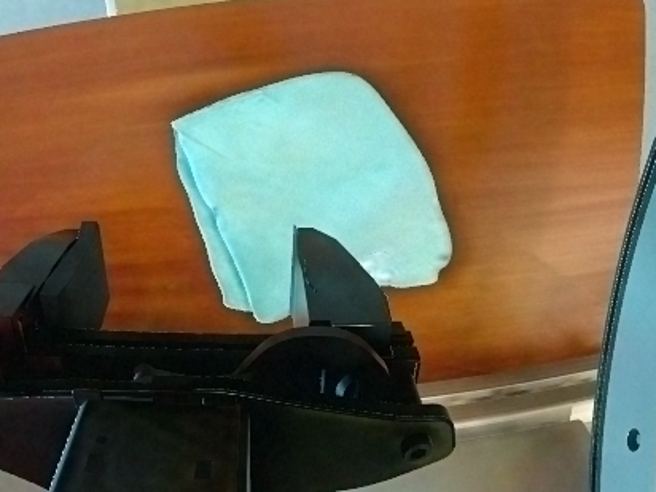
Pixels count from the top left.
Work out how far the point at (281, 465) is from the camera's viewpoint.

100 millimetres.

Estimate, in the real 3D scene, the distance from the folded cloth at (225, 161) to the point at (281, 465).

168 millimetres.

The point at (15, 171) is how far from the camera?

251 millimetres.

Which is at a greater distance from the camera, the point at (77, 123) or the point at (309, 365)?

The point at (77, 123).

how far is the point at (309, 365) from the point at (266, 433) in real life

14 millimetres.

Estimate depth: the point at (266, 433).

96 millimetres.

Could you estimate how far the folded cloth at (225, 161) is from the camera?

246 millimetres.

What depth does the camera see the point at (570, 129) at?

263 millimetres.

